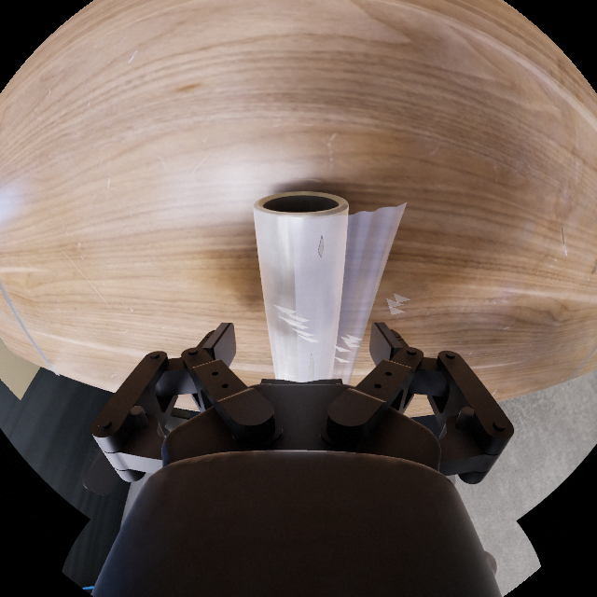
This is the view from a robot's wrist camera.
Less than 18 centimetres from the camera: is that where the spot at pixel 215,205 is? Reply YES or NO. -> YES
